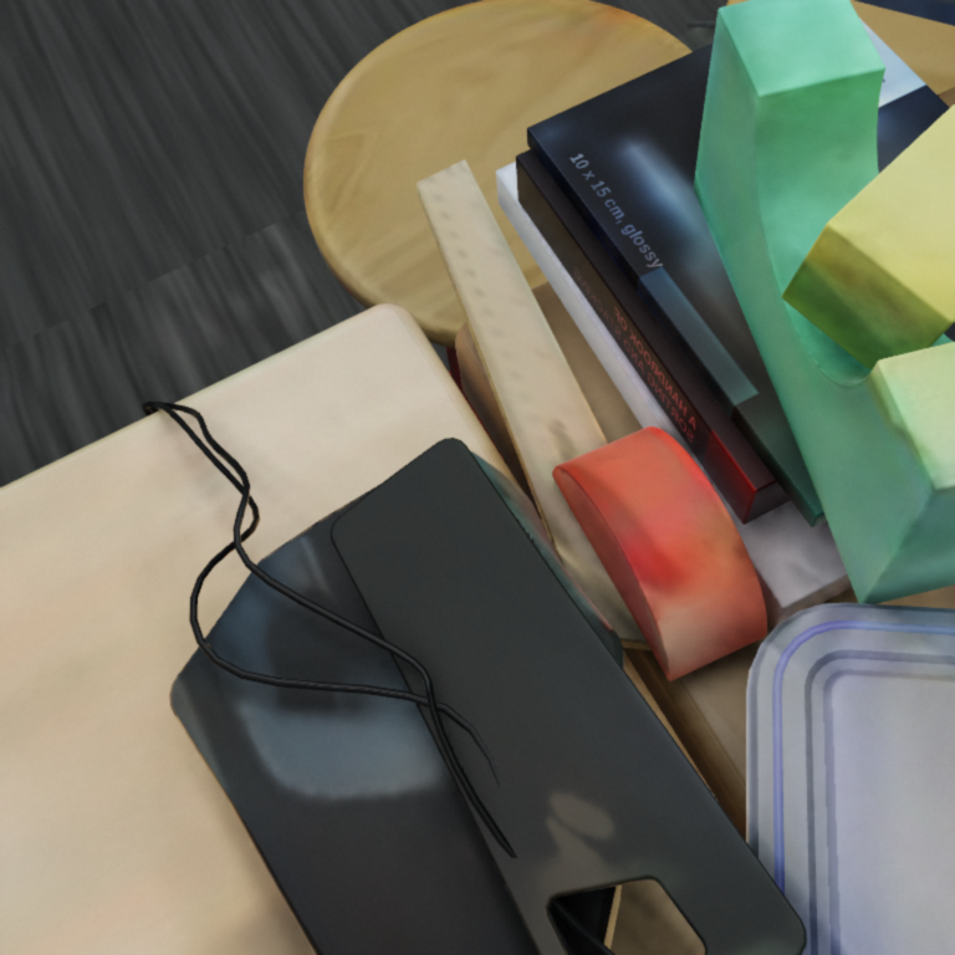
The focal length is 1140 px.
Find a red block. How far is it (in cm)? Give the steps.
Position in the image: (684, 541)
Edge pixels: (610, 442), (730, 652)
Apparent span = √((730 − 610)² + (652 − 442)²) = 242 px
Real span ≈ 7.6 cm
Depth = focal length × real span / apparent span = 1140 × 7.6 / 242 = 35.8 cm
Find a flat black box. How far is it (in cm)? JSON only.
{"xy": [598, 156], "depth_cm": 39.4}
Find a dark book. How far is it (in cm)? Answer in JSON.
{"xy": [614, 306], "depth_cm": 38.3}
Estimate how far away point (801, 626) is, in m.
0.307
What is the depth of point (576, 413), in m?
0.403
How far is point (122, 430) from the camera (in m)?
0.425
